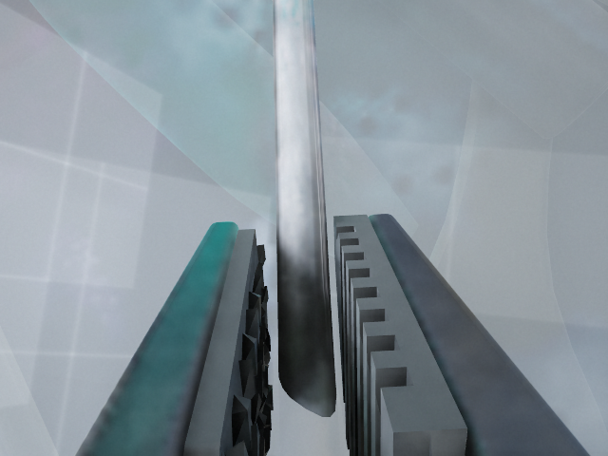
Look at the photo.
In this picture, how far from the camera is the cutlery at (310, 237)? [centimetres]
Approximately 6.2 centimetres
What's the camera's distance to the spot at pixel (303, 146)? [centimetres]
Approximately 6.1 centimetres
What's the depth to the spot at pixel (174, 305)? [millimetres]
Approximately 44 millimetres
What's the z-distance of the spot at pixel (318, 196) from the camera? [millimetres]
Approximately 61 millimetres
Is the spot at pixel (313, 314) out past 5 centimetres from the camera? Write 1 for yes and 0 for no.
1
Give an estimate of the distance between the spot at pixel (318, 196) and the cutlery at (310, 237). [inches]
Approximately 0.2 inches
